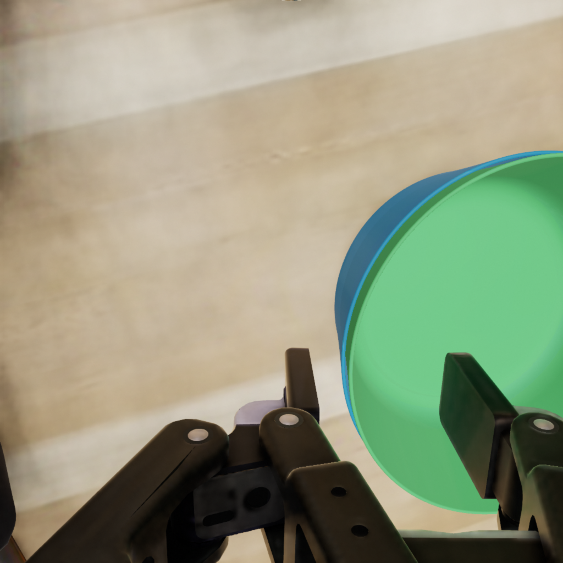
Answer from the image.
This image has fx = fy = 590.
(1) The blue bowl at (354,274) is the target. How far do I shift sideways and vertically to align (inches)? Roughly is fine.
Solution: left: 0 inches and up: 1 inch
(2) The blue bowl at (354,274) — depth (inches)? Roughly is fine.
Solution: approx. 7 inches
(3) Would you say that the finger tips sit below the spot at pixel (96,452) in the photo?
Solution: no
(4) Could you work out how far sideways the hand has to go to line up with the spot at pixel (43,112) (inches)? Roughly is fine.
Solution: left: 4 inches
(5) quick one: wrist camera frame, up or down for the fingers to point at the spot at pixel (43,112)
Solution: up
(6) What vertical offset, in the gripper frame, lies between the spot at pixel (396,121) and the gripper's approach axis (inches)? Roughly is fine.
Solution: up: 3 inches
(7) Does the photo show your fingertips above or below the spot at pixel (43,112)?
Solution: below
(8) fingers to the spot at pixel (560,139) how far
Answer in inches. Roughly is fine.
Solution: approx. 5 inches
